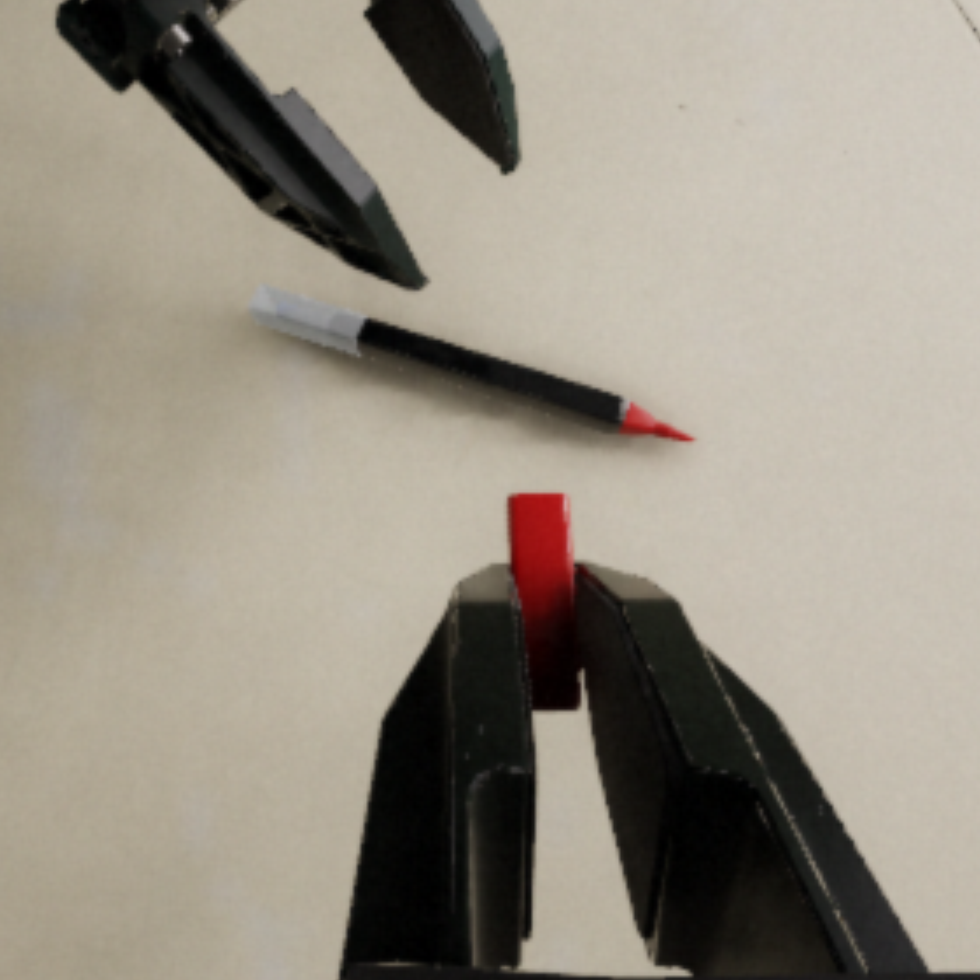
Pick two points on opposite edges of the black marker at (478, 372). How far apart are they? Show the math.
Physical size ≈ 10.9 cm
Edge pixels: (357, 334), (695, 440)
Size in pixels = √((695 - 357)² + (440 - 334)²) = 354 px
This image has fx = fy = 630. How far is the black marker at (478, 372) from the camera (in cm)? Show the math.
Depth = focal length · physical size / size in pixels = 630 · 10.9 / 354 = 19.4 cm
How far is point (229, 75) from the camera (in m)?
0.126
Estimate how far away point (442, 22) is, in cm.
15.2
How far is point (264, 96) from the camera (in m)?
0.126
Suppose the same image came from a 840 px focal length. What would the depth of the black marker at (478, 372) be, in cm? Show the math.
Depth = focal length · physical size / size in pixels = 840 · 10.9 / 354 = 25.9 cm
